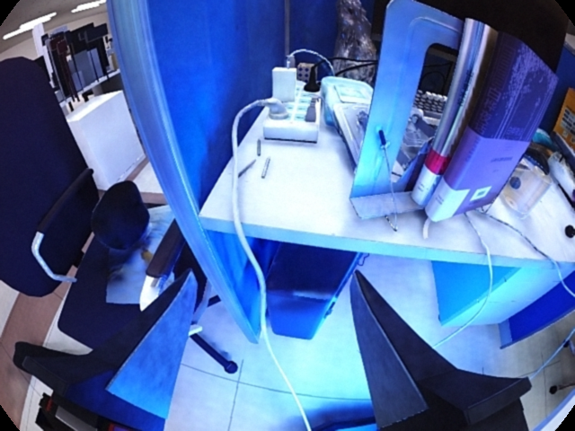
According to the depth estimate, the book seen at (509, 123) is one hundred forty-three millimetres from the camera.
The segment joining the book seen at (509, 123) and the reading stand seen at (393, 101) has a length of one hundred twenty-five millimetres.
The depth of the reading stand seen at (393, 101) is one hundred seventy-five millimetres.
